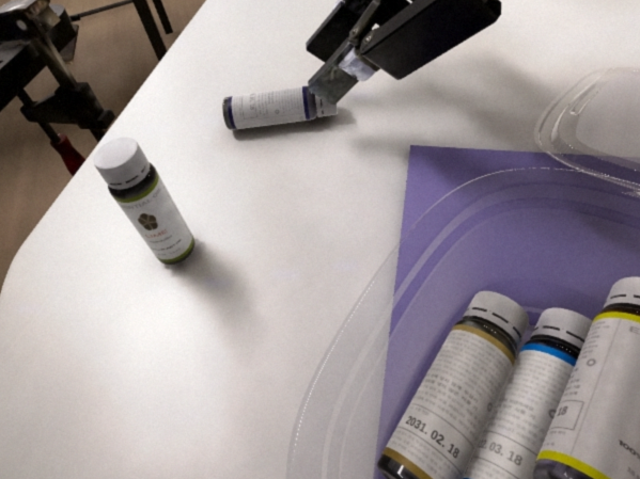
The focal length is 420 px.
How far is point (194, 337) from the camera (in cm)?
20.5
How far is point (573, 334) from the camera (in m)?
0.151
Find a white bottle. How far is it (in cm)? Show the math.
Position in the image: (264, 111)
Edges: (223, 114), (316, 101)
Size in the image = √((316 − 223)² + (114 − 101)²) = 94 px
Physical size ≈ 6.4 cm
Distance from the camera = focal length × physical size ÷ size in the image = 420 × 6.4 ÷ 94 = 28.6 cm
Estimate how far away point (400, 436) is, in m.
0.142
